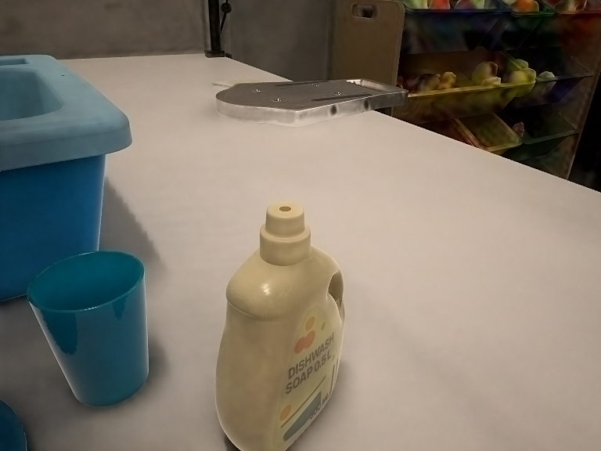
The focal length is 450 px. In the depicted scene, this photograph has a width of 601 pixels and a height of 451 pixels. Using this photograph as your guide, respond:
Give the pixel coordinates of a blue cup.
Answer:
(99, 367)

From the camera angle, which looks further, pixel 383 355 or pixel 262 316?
pixel 383 355

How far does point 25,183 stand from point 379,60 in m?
1.037

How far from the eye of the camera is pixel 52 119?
205 mm

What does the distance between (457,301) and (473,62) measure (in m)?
1.470

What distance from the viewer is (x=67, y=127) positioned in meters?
0.202

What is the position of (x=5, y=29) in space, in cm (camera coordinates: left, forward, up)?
(62.0, 94.7, 41.2)

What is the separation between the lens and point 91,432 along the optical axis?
0.174 m

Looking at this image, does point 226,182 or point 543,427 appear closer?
point 543,427

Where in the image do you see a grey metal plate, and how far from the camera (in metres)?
(294, 113), 0.550 metres

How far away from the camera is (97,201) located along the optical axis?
0.243 metres

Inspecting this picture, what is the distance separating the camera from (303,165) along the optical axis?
0.439 metres

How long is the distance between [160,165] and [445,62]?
136.3 centimetres

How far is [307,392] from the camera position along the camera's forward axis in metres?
0.164

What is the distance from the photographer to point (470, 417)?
0.601 ft

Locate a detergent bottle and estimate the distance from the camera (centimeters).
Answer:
(257, 373), 14.3 centimeters

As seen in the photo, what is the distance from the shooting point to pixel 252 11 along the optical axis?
118.7 centimetres

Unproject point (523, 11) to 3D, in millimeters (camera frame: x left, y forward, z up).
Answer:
(-619, 1248, 593)

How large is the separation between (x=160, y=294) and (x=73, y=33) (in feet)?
3.233
